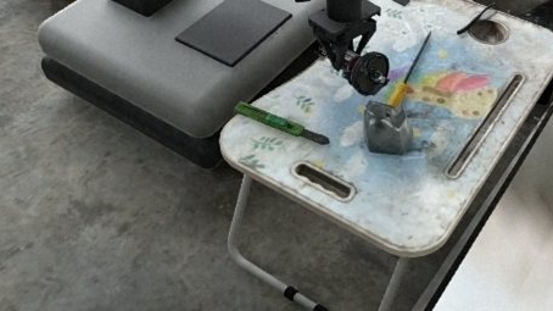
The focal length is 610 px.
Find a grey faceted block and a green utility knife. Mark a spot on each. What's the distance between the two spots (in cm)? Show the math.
Grey faceted block: pixel (383, 125), depth ≈ 92.4 cm
Green utility knife: pixel (245, 107), depth ≈ 102.1 cm
Gap across the image ≈ 22.1 cm
Depth gap = 102.1 − 92.4 = 9.7 cm
Total distance = √(gap across the image² + depth gap²) = √(22.1² + 9.7²) = 24.1 cm
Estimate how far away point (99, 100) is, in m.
1.257
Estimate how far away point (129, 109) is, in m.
1.219
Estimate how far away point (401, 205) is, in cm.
89.3
